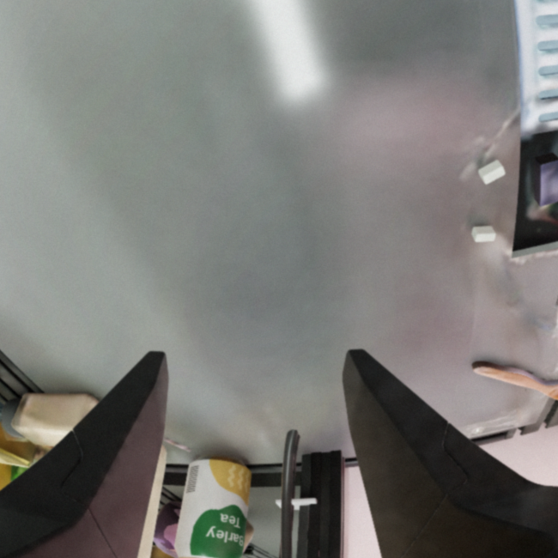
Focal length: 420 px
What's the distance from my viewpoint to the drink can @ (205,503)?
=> about 358 millimetres
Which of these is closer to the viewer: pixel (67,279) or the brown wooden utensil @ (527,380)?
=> pixel (67,279)
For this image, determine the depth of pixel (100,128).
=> about 164 millimetres
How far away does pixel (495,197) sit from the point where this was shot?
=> about 183 millimetres
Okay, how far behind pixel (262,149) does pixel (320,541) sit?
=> about 155 millimetres
